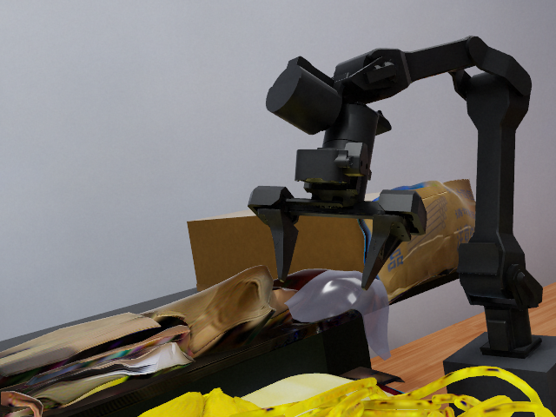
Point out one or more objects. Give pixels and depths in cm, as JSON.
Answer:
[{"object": "crumpled brown wrapping", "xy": [101, 358], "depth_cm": 76.6}]

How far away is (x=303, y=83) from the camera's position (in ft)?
1.983

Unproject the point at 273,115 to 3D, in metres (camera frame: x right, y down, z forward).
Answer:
(-0.016, -0.307, 1.942)

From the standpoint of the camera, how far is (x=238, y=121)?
6.133ft

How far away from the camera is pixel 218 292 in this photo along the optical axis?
86.1 centimetres

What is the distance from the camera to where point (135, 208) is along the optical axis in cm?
167.4

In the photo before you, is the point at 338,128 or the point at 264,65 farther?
the point at 264,65

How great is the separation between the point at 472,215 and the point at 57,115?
1.084 meters

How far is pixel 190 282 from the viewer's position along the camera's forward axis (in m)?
1.757

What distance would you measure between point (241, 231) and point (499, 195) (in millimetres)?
601

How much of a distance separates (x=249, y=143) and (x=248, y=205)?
4.123 ft

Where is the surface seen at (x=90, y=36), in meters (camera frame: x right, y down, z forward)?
(-0.516, -0.475, 1.627)

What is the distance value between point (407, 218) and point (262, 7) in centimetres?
151.1

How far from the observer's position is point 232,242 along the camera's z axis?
50.92 inches

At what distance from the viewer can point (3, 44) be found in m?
1.505

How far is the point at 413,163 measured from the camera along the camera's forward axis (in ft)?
7.490

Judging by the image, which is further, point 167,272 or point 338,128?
point 167,272

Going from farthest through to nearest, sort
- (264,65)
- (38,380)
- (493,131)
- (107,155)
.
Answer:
(264,65) > (107,155) > (493,131) > (38,380)
